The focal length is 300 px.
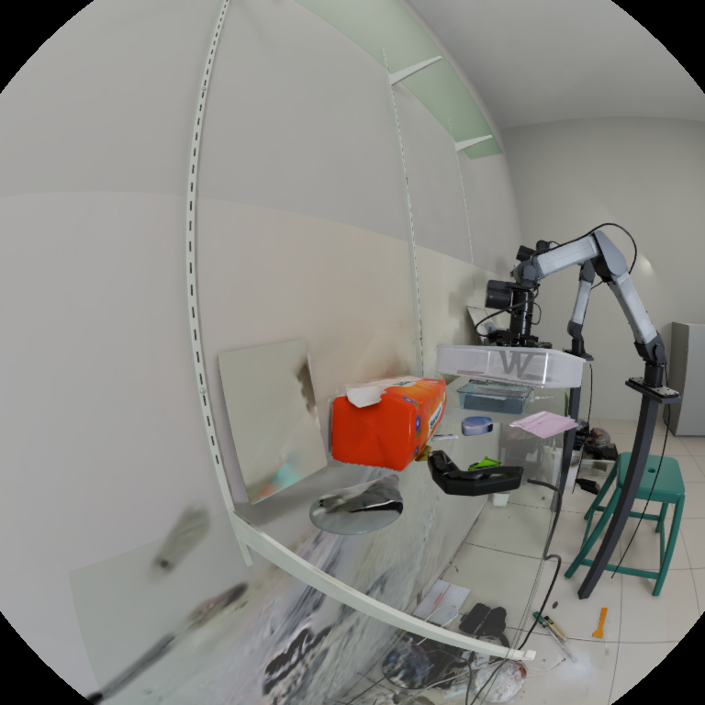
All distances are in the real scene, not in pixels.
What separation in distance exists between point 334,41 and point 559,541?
2044mm

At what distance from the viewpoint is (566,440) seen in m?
1.170

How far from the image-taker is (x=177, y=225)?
0.965 ft

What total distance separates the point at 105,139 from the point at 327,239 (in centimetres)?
38.0

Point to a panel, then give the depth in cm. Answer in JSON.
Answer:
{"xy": [273, 377], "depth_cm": 40.3}

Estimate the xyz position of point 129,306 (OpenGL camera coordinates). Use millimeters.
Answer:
(-240, 50, -260)

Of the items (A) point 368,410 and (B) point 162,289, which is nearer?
(B) point 162,289

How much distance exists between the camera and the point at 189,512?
1.012 ft

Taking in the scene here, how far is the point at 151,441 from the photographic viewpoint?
28.0 cm

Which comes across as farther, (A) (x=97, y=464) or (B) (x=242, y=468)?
(B) (x=242, y=468)

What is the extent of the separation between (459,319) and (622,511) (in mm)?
879

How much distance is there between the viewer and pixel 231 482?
0.361 meters

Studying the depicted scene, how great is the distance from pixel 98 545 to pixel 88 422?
0.152 m

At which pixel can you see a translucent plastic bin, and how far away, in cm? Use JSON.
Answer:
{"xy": [465, 357], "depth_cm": 72.2}

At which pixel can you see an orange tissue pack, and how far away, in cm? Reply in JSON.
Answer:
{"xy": [378, 422], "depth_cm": 43.6}

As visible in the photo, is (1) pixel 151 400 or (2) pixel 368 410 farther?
(2) pixel 368 410

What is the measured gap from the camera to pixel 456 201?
3.259 ft

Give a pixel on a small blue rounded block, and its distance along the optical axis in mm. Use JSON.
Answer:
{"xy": [469, 428], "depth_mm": 504}

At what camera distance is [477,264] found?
1167mm

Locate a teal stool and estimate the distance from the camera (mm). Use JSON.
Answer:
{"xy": [665, 483], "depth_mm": 596}

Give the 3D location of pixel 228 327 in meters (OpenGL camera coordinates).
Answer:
(-0.158, 0.032, -0.359)

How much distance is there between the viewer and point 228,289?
1.168 feet
